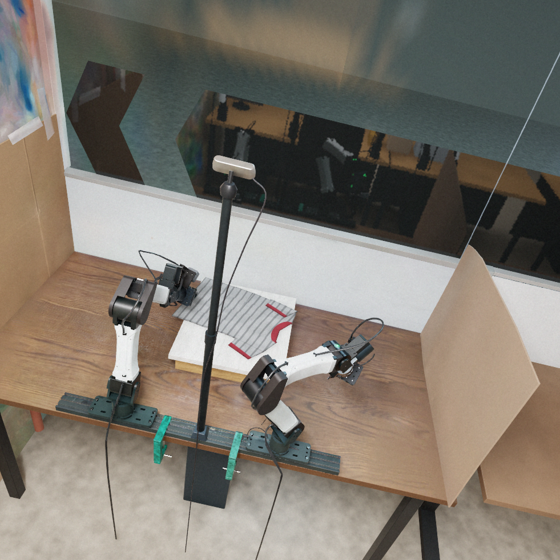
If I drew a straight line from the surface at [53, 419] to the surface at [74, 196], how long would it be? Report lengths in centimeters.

The surface at [53, 419] and the surface at [74, 196] are 109 centimetres apart.

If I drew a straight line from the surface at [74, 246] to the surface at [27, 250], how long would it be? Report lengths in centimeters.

The surface at [74, 246] and the surface at [27, 250] are 35 centimetres apart.

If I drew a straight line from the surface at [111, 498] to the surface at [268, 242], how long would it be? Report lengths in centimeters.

The surface at [111, 498] and the surface at [268, 242] are 112 centimetres apart.

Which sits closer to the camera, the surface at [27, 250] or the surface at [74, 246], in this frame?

Between the surface at [74, 246] and the surface at [27, 250], the nearer to the camera turns out to be the surface at [27, 250].

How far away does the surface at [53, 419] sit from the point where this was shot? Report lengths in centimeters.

The camera sees the surface at [53, 419] at a depth of 226 centimetres.

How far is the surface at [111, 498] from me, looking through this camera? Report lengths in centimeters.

The surface at [111, 498] lies at roughly 164 centimetres from the camera.

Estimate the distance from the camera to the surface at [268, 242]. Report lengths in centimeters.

As far as I can tell, the surface at [268, 242] is 194 centimetres from the camera.

